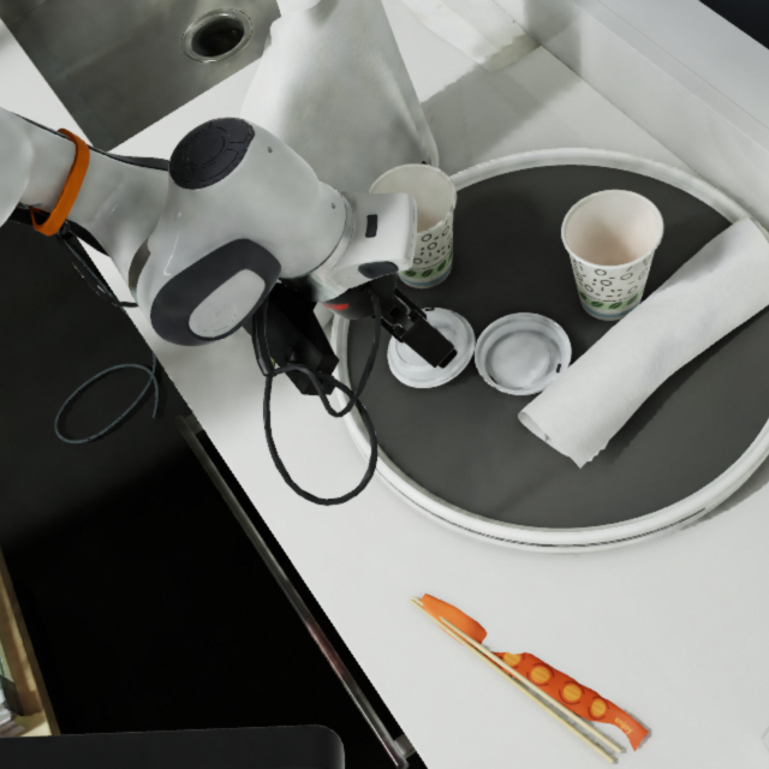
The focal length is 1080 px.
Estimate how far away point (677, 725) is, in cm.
89.1
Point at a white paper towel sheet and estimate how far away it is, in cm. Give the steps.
Pixel: (657, 352)
Edges: (629, 313), (677, 368)
Size in the image = sqrt((677 - 629)^2 + (368 - 313)^2) = 73 px
True size ≈ 6.8 cm
Depth = focal length * true size / size in the image = 1080 * 6.8 / 73 = 100.6 cm
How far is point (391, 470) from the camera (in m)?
1.02
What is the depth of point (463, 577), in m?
0.99
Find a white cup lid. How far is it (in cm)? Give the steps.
Pixel: (534, 353)
Edges: (490, 384), (553, 320)
Size in the image = sqrt((553 - 490)^2 + (384 - 320)^2) = 90 px
True size ≈ 9.1 cm
Depth = focal length * true size / size in the image = 1080 * 9.1 / 90 = 109.2 cm
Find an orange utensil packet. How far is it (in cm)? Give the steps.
Pixel: (531, 666)
Edges: (507, 652), (642, 739)
Size in the image = sqrt((642 - 507)^2 + (739 - 652)^2) = 161 px
True size ≈ 13.0 cm
Depth = focal length * true size / size in the image = 1080 * 13.0 / 161 = 87.2 cm
